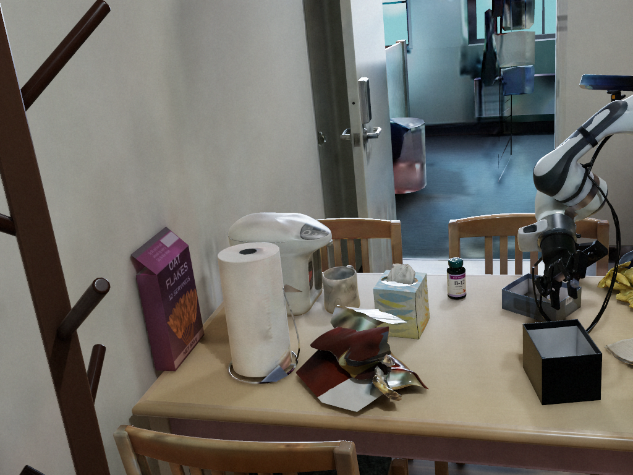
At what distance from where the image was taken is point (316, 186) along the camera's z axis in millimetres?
3174

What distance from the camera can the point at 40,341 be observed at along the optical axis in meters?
1.394

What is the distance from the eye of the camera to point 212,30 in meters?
2.142

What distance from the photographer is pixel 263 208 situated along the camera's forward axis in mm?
2553

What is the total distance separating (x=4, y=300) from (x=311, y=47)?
2.095 m

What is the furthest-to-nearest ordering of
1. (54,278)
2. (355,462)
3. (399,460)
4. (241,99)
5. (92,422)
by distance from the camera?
(241,99) > (399,460) > (355,462) > (92,422) > (54,278)

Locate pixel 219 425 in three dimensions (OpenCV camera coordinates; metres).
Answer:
(-0.217, 0.421, 1.658)

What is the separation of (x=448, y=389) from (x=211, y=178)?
94.1cm

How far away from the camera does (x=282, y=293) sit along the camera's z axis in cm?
170.3

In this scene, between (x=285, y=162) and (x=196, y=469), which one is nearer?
(x=196, y=469)

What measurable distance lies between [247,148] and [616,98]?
1.116 metres

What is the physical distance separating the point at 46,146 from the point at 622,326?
4.463 ft

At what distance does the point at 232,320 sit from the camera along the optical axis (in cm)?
168.4

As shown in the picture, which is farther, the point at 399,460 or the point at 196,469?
the point at 399,460

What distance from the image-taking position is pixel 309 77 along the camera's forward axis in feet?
10.092

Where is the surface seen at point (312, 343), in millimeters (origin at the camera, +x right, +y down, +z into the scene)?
(-9, 244, 1703)

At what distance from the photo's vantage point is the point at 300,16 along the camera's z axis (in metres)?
2.953

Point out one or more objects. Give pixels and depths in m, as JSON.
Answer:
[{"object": "coat stand", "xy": [53, 319], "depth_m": 0.911}, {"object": "cereal box", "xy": [160, 292], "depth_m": 1.719}, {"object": "paper towel roll", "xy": [246, 292], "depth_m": 1.644}, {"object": "black box", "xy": [571, 362], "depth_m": 1.476}, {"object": "door", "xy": [375, 199], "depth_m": 3.428}, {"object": "chair", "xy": [359, 229], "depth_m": 2.383}]
